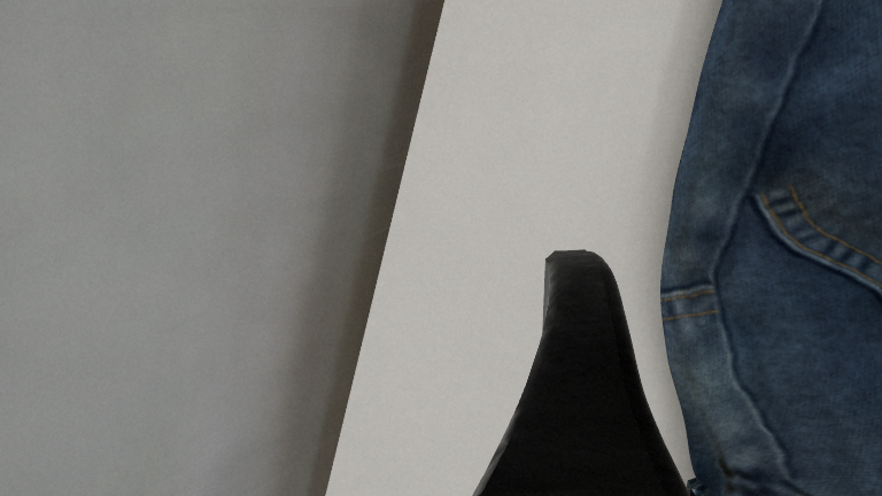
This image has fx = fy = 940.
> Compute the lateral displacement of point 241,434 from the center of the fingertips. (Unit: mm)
118 mm to the left, approximately.
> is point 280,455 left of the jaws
yes
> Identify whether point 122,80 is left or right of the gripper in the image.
Going by the photo, left.
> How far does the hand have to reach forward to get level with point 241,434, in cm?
Approx. 18.4 cm.
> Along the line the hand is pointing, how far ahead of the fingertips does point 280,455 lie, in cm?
Roughly 20.4 cm ahead of the tips.
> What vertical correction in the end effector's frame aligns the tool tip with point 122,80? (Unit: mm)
It's 27 mm down.
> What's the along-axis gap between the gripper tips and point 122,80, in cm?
14.6 cm ahead.
